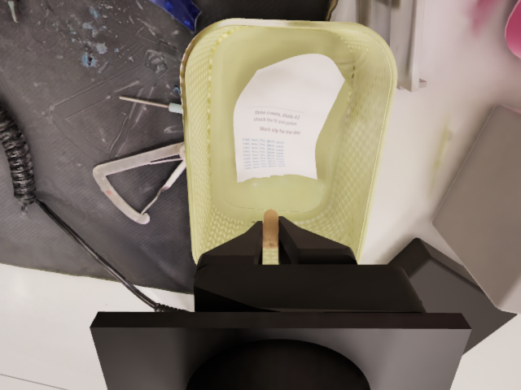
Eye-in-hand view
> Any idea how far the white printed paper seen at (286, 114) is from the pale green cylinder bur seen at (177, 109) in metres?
0.085
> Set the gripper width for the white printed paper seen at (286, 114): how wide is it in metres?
0.066
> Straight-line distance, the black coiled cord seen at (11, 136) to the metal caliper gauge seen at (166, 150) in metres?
0.116
